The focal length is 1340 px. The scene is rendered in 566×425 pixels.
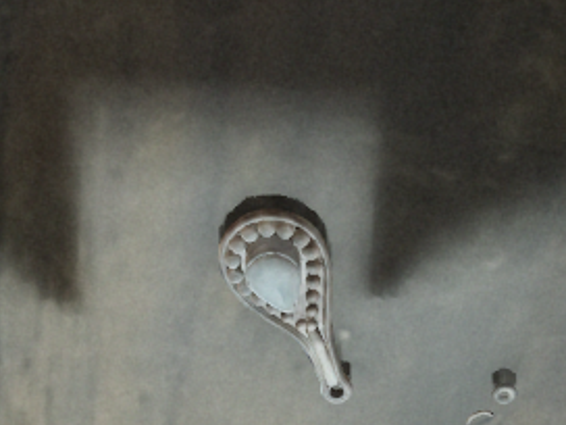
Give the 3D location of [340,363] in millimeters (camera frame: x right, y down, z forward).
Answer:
(6, 15, 134)

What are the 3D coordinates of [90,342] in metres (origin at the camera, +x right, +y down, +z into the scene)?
(-0.019, 0.013, 0.135)

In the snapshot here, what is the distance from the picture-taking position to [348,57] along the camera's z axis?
0.388 feet

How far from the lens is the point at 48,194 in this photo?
4.95 inches

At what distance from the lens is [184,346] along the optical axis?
135mm

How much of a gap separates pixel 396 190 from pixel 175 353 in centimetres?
2.8

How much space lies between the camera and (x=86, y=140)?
123 mm

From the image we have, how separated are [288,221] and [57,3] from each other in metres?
0.029

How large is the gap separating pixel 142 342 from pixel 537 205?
41 mm

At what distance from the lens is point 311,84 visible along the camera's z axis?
0.393 ft

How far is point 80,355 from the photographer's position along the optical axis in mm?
136

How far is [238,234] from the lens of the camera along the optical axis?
126 millimetres

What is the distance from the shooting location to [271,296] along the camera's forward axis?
0.125 m

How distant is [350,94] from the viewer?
0.120 meters

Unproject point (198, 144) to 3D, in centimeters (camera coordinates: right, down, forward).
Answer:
(-0.8, -0.6, 12.3)
